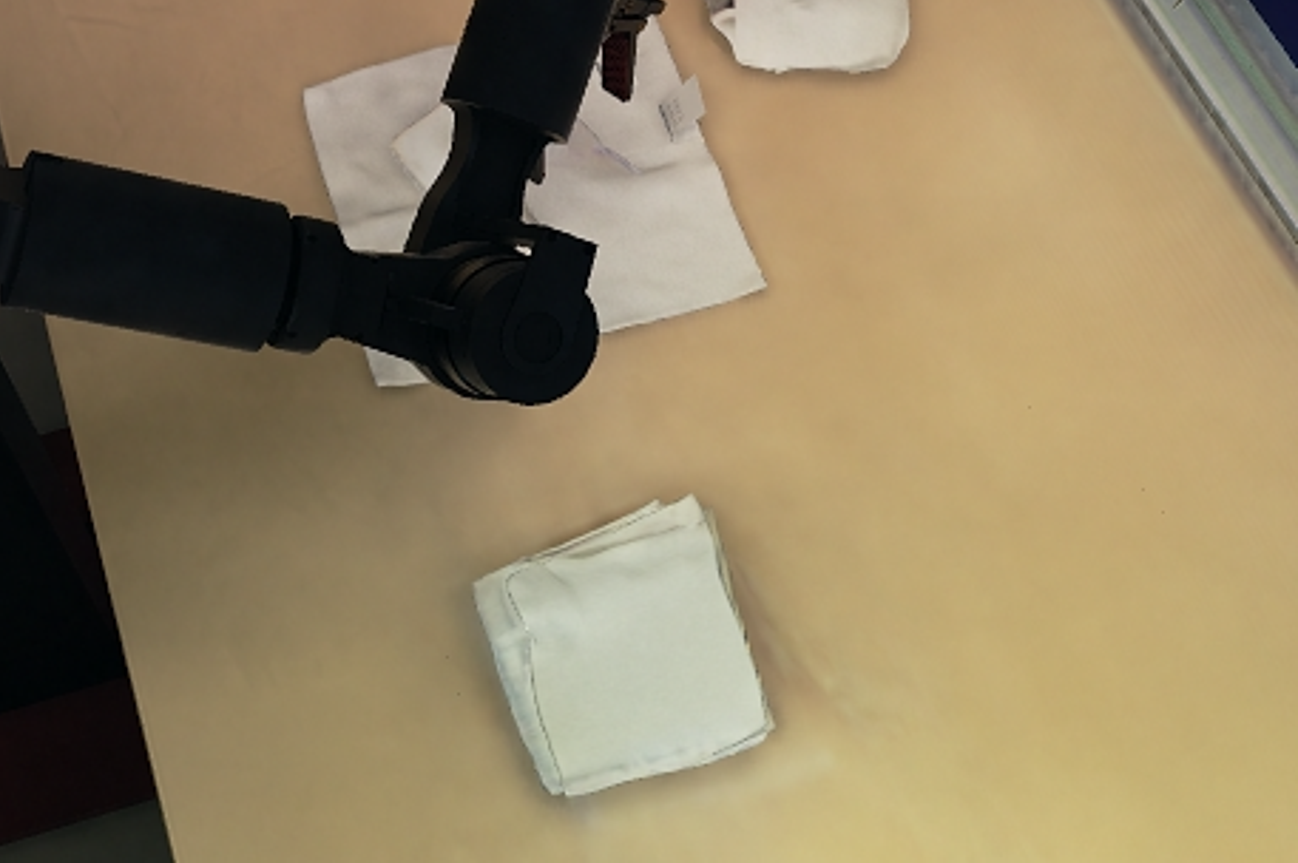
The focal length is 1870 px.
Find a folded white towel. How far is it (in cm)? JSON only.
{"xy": [657, 637], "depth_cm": 121.9}
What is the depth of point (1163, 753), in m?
1.213
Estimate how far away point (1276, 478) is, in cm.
130.6
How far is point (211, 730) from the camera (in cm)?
127.4
